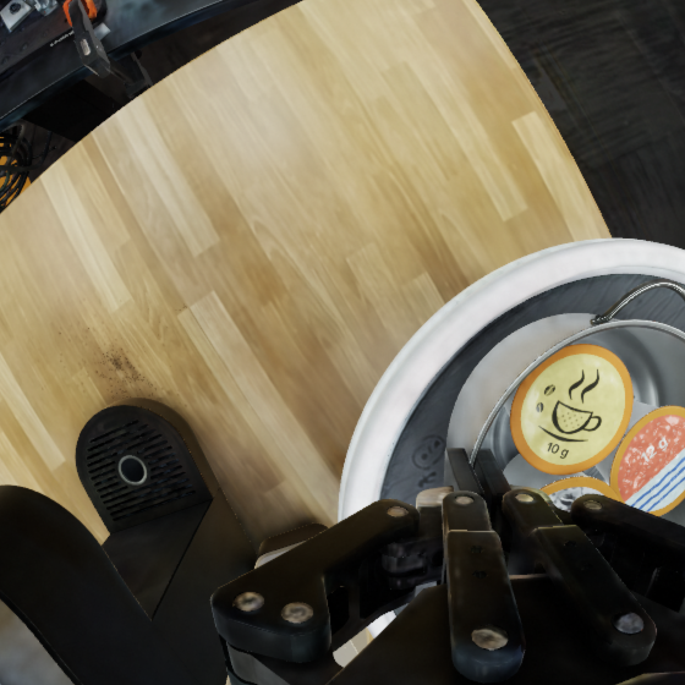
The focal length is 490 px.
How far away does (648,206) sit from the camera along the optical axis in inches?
43.29

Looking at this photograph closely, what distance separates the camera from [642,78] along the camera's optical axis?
3.431 feet

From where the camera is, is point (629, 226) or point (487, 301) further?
point (629, 226)

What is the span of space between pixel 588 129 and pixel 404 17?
0.952 m

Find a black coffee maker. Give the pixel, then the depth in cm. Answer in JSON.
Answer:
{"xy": [130, 485], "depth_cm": 39.9}

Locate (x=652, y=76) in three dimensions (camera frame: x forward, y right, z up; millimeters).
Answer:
(1043, 846, 789)

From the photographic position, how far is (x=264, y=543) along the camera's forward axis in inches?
16.78

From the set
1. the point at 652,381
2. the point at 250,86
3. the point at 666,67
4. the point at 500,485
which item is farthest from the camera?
the point at 666,67

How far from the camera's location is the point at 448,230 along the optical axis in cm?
39.8

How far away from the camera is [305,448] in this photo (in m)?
0.425

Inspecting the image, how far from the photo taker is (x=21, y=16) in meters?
0.337

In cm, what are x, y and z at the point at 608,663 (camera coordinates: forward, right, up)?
(6.0, 4.4, -5.4)

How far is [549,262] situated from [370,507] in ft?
0.463

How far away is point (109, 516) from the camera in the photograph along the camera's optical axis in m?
0.404

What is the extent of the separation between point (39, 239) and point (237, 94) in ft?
0.739

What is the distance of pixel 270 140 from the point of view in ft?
1.271

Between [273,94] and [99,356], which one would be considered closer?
[273,94]

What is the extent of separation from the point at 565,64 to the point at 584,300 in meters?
1.196
